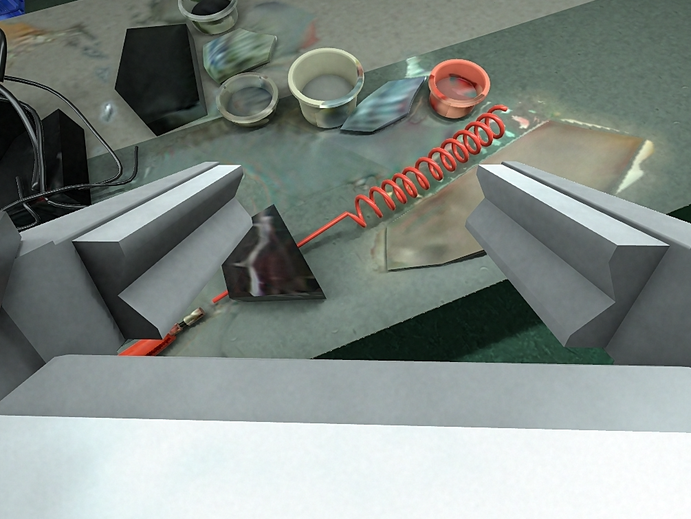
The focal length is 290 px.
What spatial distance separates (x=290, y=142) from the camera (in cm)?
68.7

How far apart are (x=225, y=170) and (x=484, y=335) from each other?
139.9 cm

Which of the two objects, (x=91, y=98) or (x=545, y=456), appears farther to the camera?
(x=91, y=98)

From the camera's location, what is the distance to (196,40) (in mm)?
798

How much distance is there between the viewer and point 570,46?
0.762 metres

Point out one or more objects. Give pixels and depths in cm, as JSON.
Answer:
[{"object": "black polygonal slab", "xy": [155, 75], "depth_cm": 70.7}, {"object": "grey-beige tub", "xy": [251, 93], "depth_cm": 70.8}, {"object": "orange-red round container", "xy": [463, 90], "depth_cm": 68.5}]

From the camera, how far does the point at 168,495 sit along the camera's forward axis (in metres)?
0.015

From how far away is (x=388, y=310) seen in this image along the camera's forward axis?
56.0 cm

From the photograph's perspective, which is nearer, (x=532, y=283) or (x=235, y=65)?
(x=532, y=283)

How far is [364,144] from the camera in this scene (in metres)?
0.681

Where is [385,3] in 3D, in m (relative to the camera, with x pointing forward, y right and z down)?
(0.828, 0.116, -0.742)

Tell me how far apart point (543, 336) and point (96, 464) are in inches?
61.64

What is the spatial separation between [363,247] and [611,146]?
0.611 m

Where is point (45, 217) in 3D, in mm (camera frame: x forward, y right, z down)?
(609, -638, -89)

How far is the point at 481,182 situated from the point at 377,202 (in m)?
0.553

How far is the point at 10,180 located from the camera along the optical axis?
0.593 metres

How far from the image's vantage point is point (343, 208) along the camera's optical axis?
63.0 centimetres

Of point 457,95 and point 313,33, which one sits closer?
point 457,95
